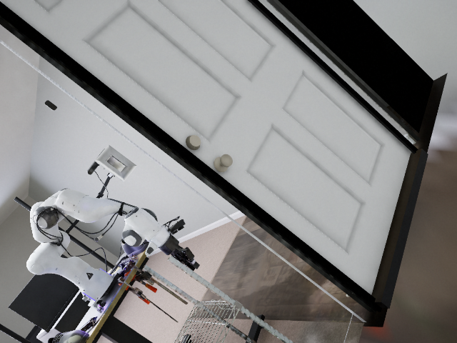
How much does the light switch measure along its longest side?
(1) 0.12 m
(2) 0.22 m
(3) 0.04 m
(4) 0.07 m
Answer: (1)
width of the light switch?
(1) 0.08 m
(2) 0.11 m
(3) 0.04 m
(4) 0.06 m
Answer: (1)
